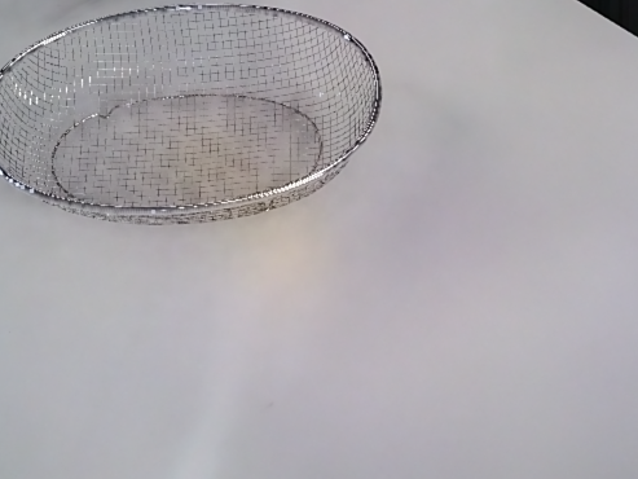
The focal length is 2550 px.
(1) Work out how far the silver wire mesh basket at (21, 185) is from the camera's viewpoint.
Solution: 1.89 metres
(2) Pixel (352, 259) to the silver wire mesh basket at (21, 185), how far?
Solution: 0.25 metres
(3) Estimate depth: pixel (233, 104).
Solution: 2.02 metres
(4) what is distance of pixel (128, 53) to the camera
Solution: 2.02 metres
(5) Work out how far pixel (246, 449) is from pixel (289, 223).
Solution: 0.21 metres
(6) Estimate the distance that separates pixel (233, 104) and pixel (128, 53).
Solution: 0.09 metres
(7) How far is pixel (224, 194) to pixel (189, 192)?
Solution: 0.03 metres
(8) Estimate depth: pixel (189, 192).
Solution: 1.97 metres
